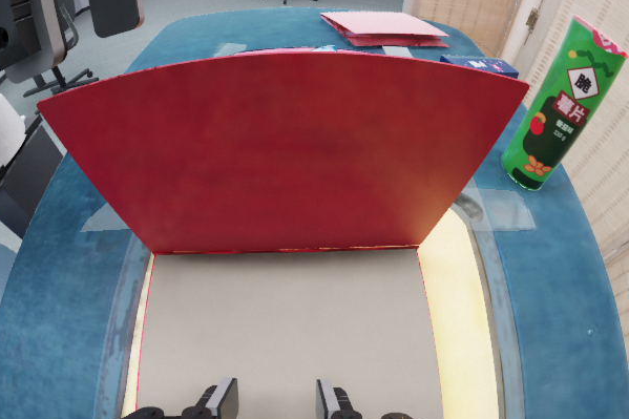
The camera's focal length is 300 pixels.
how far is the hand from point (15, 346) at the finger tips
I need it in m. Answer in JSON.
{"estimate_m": 0.275}
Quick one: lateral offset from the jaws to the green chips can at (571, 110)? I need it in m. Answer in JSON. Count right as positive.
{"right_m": 0.274}
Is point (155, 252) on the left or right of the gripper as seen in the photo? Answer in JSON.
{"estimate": "left"}
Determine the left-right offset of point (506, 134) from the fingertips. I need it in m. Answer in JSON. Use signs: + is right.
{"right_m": 0.310}
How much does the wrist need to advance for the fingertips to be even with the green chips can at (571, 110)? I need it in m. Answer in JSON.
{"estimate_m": 0.032}
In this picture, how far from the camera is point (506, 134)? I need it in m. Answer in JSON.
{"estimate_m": 0.335}
